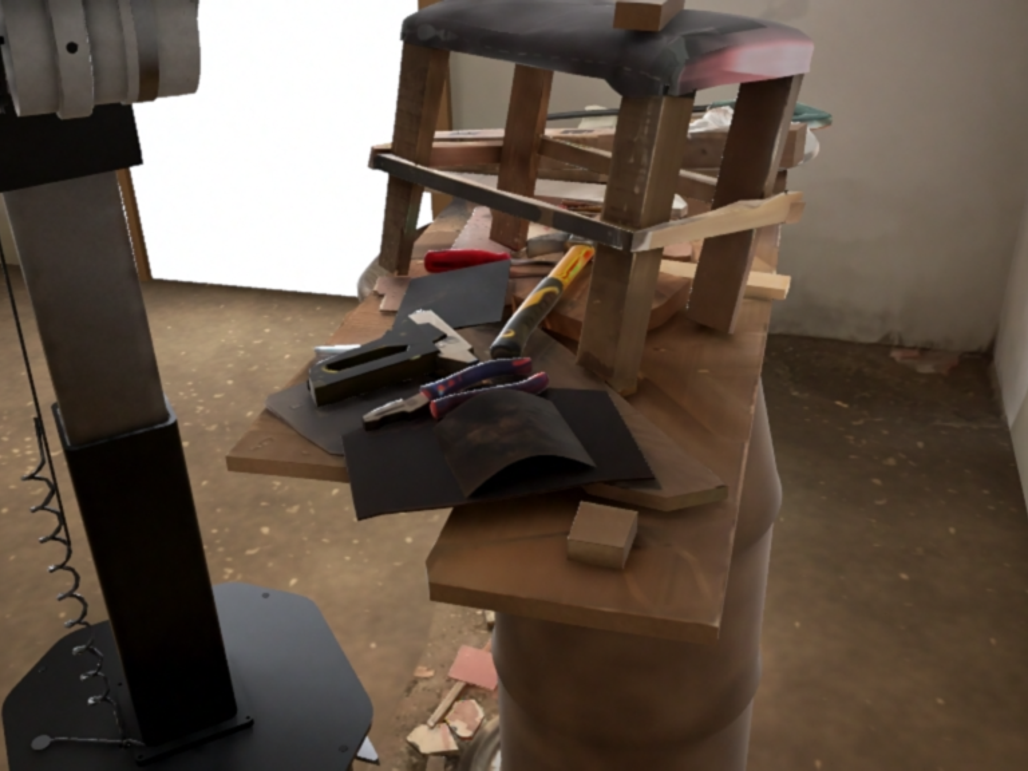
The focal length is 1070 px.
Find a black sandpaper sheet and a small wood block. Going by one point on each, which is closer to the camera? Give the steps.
Black sandpaper sheet: at (478, 431), depth ≈ 88.1 cm
Small wood block: at (597, 542), depth ≈ 78.7 cm
Compare the depths: 78.7 < 88.1
Closer to the camera: small wood block
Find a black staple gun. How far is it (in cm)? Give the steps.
Location: (418, 346)
Edges: (309, 373), (460, 336)
Size in the image = √((460 - 309)² + (373 - 336)²) = 155 px
Physical size ≈ 15.2 cm
Distance from the camera = focal length · physical size / size in the image = 1070 · 15.2 / 155 = 104.9 cm
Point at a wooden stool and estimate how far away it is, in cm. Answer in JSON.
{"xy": [671, 83], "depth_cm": 88.1}
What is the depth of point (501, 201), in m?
1.033
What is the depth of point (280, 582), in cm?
226.3
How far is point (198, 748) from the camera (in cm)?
154.8
